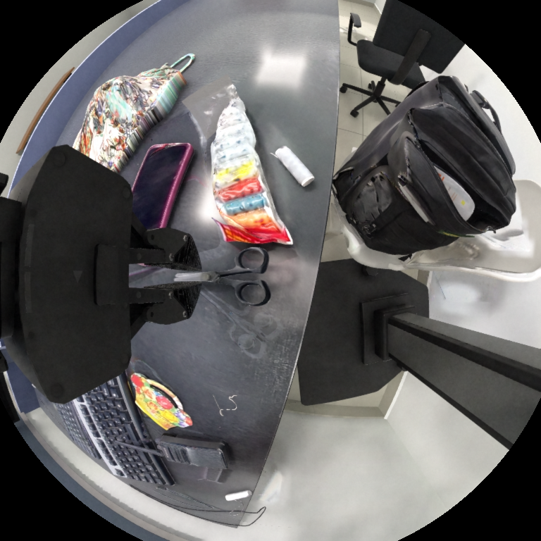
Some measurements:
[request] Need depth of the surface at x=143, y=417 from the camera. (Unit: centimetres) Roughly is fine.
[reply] About 24 cm
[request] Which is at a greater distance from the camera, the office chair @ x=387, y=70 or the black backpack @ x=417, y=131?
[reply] The office chair
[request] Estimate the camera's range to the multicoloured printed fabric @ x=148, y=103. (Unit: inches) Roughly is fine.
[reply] About 9 in
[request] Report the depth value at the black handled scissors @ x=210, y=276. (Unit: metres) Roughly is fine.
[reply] About 0.21 m
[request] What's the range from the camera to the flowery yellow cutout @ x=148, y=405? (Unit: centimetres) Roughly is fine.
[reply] About 24 cm
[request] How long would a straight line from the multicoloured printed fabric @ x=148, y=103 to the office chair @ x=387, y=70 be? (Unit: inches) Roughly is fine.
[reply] About 45 in
